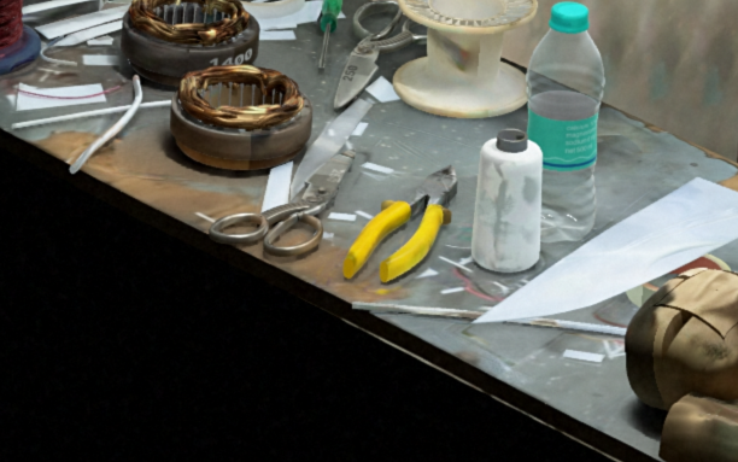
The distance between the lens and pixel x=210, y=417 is 4.44 m.
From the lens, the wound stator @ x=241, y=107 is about 4.42 m away.
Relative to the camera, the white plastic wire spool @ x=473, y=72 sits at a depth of 4.58 m.
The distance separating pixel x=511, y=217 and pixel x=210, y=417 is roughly 0.38 m.
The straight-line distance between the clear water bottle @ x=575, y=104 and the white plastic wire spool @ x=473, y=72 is 0.34 m.
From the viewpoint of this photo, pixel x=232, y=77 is 4.51 m away.
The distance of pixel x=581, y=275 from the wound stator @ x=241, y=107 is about 0.40 m.
